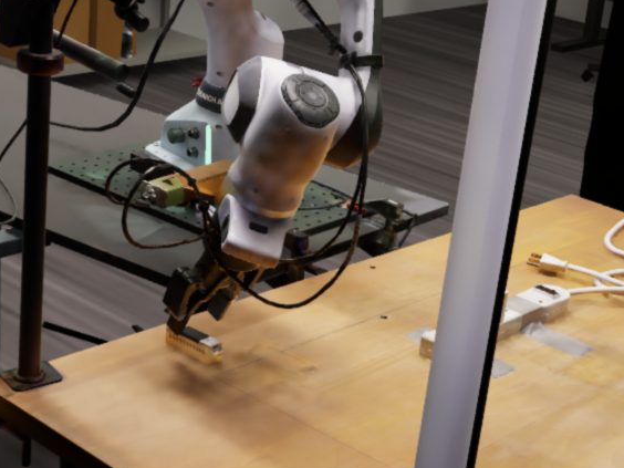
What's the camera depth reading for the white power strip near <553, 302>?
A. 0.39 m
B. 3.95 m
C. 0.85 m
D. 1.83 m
D
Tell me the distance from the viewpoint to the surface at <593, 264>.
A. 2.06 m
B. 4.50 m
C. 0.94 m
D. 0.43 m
A
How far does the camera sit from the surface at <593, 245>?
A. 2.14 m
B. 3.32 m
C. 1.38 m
A
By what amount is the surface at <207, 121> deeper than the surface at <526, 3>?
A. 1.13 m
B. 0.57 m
A
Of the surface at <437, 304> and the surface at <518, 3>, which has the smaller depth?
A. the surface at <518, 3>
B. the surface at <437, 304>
A
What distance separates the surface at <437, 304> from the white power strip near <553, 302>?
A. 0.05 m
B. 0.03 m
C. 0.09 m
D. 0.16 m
D
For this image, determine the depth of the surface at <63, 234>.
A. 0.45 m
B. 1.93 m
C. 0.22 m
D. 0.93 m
B
